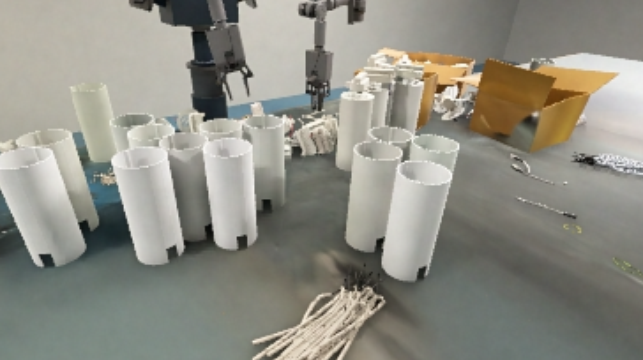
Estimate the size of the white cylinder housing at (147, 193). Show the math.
True size: about 20.6 cm
Edges: (136, 148), (165, 262)
Apparent size = sqrt((165 - 136)^2 + (262 - 148)^2) = 118 px
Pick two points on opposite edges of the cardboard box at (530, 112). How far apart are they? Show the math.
True size: about 23.9 cm
Edges: (526, 153), (535, 71)
Apparent size = sqrt((535 - 526)^2 + (153 - 71)^2) = 82 px
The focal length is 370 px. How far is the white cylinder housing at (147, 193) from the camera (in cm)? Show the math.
Depth = focal length * true size / apparent size = 370 * 20.6 / 118 = 64.6 cm
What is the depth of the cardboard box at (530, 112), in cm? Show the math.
Depth = focal length * true size / apparent size = 370 * 23.9 / 82 = 107.8 cm
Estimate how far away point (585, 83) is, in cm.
120.0
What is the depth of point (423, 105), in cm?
128.6
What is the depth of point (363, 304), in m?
0.575
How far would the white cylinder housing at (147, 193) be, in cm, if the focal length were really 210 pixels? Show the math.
Depth = focal length * true size / apparent size = 210 * 20.6 / 118 = 36.7 cm
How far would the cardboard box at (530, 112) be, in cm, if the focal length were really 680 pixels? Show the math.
Depth = focal length * true size / apparent size = 680 * 23.9 / 82 = 198.2 cm
